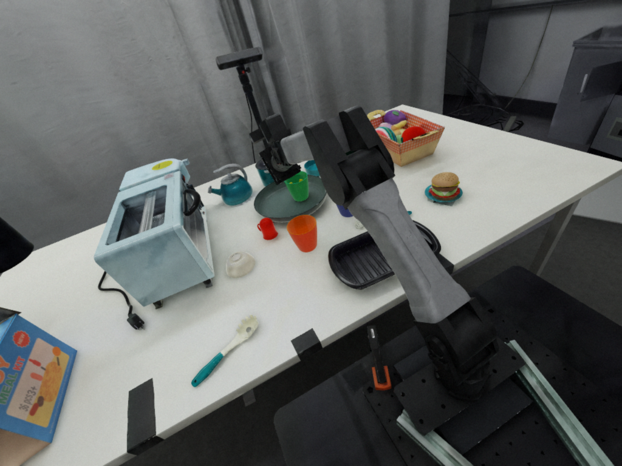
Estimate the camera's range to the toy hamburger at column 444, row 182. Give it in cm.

72.9 cm

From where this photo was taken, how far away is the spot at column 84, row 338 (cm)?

66.1 cm

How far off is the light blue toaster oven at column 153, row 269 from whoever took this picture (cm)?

61.6 cm

